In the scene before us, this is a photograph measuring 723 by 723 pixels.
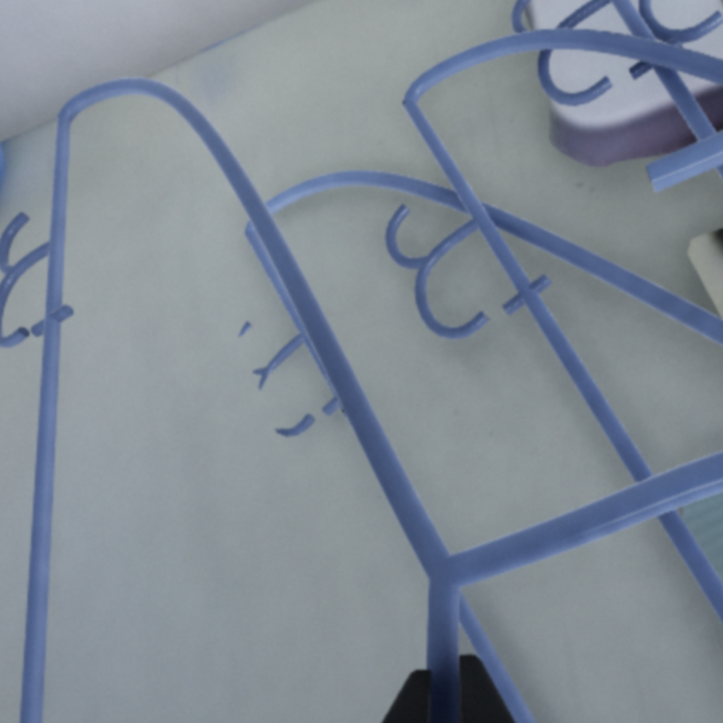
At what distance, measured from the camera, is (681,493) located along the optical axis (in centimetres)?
9.2

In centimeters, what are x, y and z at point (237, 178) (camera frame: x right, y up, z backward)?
(-3.2, 4.9, -18.4)

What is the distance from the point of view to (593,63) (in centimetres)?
21.6

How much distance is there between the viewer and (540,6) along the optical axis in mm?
240

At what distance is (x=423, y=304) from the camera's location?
204mm

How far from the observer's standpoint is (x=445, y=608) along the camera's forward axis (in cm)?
10.6

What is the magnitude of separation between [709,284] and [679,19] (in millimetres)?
96

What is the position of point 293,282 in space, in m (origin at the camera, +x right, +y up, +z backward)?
(-0.015, 0.018, -0.156)

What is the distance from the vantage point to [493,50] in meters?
0.217

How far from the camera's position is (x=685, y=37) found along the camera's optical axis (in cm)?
18.9

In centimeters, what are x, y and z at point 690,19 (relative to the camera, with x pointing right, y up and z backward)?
(10.6, 10.9, -20.6)

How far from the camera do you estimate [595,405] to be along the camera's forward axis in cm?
15.9

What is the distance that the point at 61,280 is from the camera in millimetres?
223
